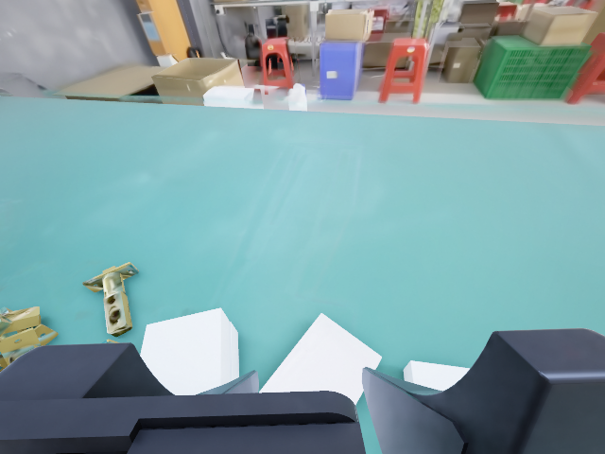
the brass latch at (114, 311) distance from viewpoint (millimetres): 301
point (202, 352) distance from viewpoint (millimetres): 219
point (574, 341) distance from viewpoint (millimetres): 44
point (96, 345) distance from viewpoint (millimetres): 46
point (351, 446) distance from viewpoint (millimetres): 31
point (221, 427) distance from viewpoint (millimetres): 33
